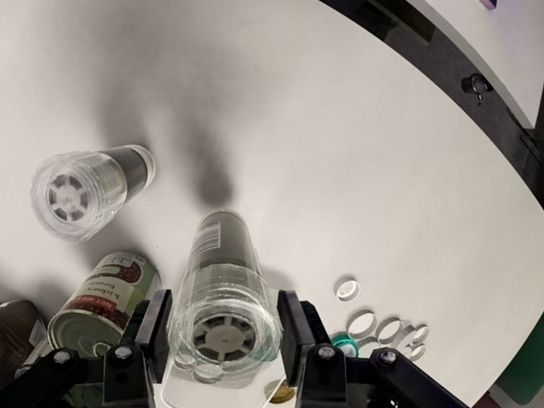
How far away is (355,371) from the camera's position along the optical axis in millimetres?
78

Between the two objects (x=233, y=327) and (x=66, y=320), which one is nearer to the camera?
(x=233, y=327)

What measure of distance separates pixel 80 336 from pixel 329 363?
188 mm

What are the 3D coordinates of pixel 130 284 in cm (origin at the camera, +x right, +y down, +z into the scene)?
(-11.5, 7.0, 21.7)

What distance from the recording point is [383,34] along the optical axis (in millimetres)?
734

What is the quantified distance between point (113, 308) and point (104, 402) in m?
0.15

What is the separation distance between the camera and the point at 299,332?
0.09 m

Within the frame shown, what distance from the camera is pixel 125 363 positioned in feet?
0.22

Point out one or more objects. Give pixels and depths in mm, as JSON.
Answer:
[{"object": "shaker", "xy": [222, 280], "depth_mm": 110}, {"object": "white cap", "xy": [388, 327], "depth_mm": 349}]

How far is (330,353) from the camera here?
0.255 ft

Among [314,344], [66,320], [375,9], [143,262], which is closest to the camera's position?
[314,344]

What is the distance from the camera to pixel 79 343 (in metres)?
0.17

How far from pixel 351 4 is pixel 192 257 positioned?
55.8 centimetres

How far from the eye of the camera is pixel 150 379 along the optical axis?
0.07 m

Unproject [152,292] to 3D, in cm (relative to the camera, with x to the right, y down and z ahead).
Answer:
(-10.6, 8.3, 24.1)

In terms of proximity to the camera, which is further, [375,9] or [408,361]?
[375,9]

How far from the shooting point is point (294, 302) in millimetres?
110
